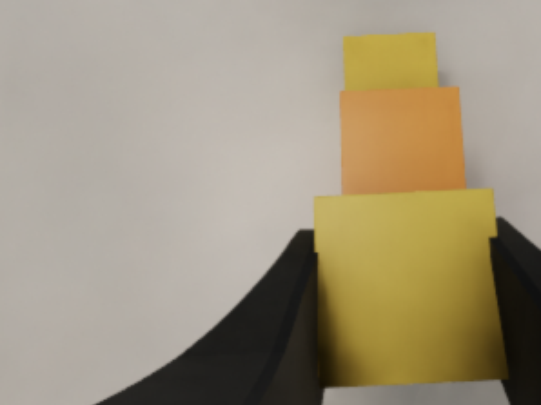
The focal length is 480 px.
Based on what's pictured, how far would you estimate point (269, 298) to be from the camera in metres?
0.09

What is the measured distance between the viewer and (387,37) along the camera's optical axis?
0.20m

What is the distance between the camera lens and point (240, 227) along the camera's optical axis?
24.3cm

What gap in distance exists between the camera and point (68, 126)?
270mm

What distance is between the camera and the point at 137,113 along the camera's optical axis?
0.26m

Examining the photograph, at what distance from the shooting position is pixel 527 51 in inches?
8.61

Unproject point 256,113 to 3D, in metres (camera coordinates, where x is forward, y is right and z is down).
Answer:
(0.248, -0.004, -0.046)

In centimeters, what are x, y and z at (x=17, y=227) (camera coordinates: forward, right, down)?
(26.9, -11.9, 1.1)

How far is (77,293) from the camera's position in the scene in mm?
258

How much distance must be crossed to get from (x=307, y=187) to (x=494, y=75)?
110 mm

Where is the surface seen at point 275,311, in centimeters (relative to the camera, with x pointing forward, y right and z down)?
(8.7, 0.2, 1.9)

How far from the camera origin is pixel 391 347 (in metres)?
0.10

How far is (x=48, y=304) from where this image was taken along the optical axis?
0.26 meters
